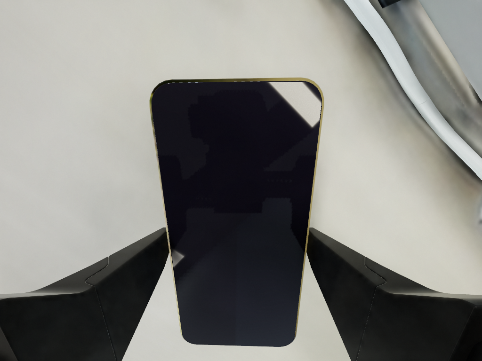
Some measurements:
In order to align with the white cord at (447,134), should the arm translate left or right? Right!
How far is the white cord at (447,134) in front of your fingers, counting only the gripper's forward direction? 50 mm ahead.
